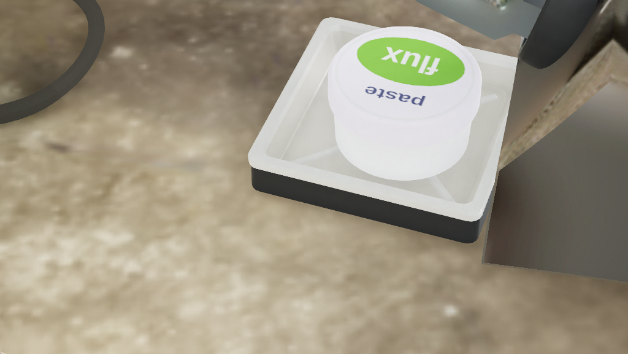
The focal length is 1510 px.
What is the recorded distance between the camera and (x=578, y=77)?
373mm

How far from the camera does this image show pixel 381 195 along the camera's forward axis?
42.2 cm

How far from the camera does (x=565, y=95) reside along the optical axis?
0.375 m

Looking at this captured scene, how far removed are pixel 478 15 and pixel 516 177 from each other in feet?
0.144

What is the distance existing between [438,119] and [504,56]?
5.5cm

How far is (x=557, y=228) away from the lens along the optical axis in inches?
15.84

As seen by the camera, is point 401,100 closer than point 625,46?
No

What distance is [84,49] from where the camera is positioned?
465mm

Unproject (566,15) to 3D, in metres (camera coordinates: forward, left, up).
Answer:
(0.387, -0.065, 0.041)

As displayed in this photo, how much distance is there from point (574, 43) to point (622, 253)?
0.059 meters

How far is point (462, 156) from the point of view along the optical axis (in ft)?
1.458

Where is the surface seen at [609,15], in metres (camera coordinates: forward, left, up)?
(0.375, -0.073, 0.040)

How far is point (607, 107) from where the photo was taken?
0.362m

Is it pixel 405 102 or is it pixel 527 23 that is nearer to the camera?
pixel 527 23

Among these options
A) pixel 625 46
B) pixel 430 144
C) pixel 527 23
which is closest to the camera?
pixel 625 46

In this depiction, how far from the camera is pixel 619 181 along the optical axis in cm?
38.3

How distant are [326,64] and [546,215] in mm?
103
